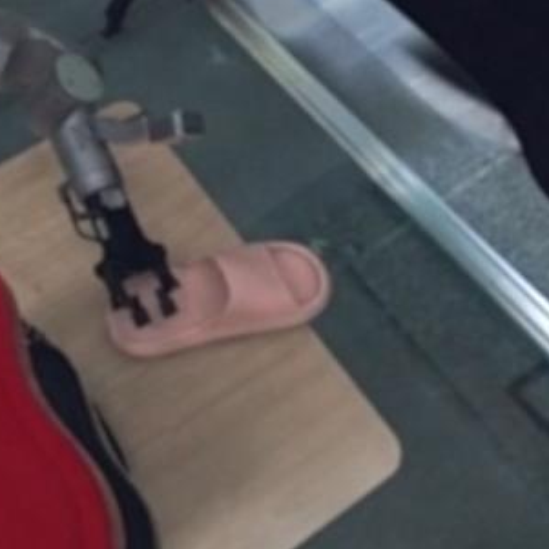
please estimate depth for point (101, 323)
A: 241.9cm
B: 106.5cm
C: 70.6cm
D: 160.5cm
C
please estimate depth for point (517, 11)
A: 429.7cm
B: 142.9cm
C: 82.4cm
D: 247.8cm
B
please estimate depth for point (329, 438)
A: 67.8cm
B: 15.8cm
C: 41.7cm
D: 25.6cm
A
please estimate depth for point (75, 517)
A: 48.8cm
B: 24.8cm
B
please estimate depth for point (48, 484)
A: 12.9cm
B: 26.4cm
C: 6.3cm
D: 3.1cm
B
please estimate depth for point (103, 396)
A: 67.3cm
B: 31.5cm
A
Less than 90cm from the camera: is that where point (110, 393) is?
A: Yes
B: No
A
